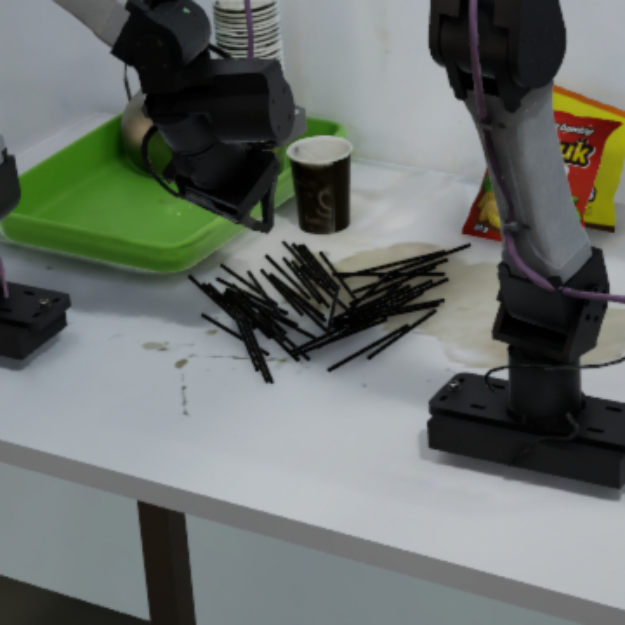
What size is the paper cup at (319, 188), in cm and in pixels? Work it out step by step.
Physical size ≈ 10.8 cm
Edge pixels: (319, 135), (319, 234)
Apparent size = 234 - 135 = 99 px
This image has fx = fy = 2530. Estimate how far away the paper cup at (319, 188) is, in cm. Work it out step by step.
Distance from the camera = focal length * physical size / apparent size = 2530 * 10.8 / 99 = 276.0 cm
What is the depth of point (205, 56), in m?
2.336
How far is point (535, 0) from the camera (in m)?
1.970
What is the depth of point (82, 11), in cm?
230.1
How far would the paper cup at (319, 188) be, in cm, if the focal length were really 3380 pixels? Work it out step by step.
Distance from the camera = focal length * physical size / apparent size = 3380 * 10.8 / 99 = 368.7 cm
